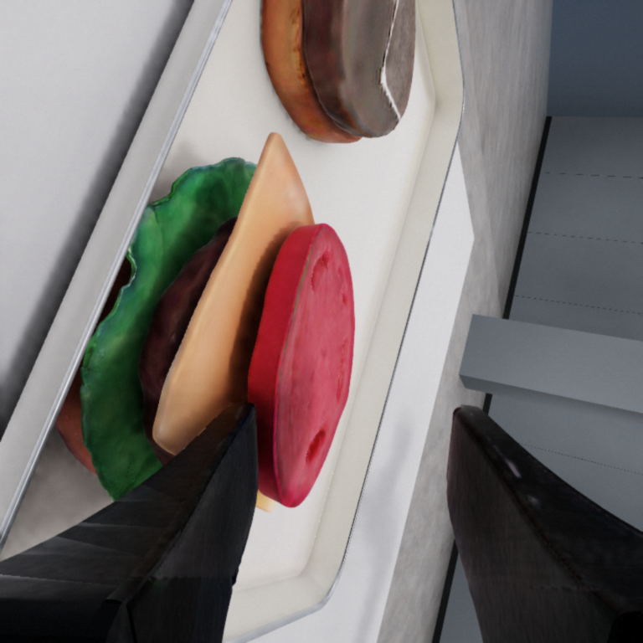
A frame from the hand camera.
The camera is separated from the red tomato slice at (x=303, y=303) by 5 inches.
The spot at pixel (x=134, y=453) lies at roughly 5 inches from the camera.
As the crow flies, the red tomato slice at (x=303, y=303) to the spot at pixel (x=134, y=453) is 2 inches.
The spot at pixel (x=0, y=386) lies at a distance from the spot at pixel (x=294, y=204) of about 4 inches.
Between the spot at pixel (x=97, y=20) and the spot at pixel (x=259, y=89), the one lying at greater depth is the spot at pixel (x=259, y=89).
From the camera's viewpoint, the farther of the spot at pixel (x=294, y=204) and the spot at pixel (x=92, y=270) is the spot at pixel (x=294, y=204).
